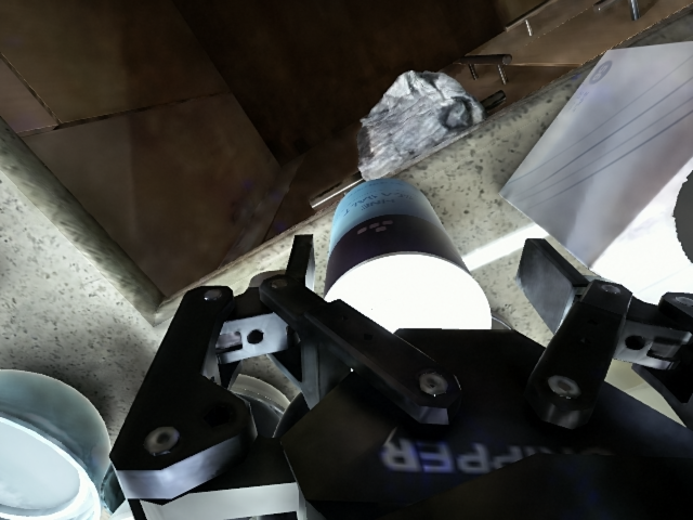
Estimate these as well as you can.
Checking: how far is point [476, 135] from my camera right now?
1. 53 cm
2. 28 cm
2.
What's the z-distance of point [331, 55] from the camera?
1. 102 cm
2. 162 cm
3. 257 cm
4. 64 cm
1.
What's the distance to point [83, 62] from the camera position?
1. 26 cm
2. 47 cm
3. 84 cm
2.
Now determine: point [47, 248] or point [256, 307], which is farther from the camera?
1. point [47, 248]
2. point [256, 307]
1.
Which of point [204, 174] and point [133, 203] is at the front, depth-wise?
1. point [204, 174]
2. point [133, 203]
2.
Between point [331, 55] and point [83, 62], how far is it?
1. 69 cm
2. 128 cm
1.
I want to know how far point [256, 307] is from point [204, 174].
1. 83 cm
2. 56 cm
2.
